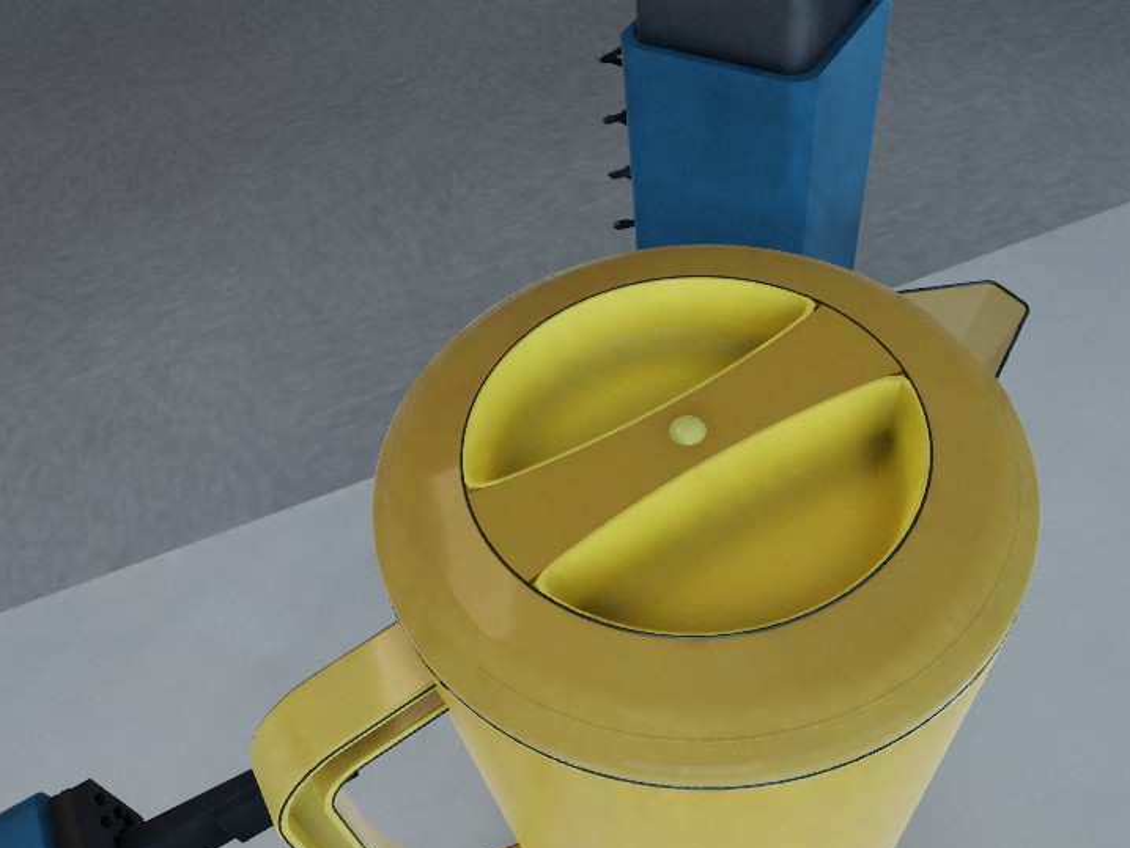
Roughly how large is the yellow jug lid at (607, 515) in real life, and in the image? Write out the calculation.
True size ≈ 14.0 cm
Opposite edges: (371, 515), (1041, 515)
Size in pixels = 1041 - 371 = 670 px
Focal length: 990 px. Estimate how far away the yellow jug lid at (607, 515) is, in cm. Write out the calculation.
Depth = focal length · true size / size in pixels = 990 · 14.0 / 670 = 20.7 cm
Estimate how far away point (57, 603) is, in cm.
54.8
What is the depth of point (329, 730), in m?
0.213
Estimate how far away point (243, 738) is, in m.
0.482
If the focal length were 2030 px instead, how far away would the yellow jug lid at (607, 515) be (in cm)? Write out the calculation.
Depth = focal length · true size / size in pixels = 2030 · 14.0 / 670 = 42.4 cm
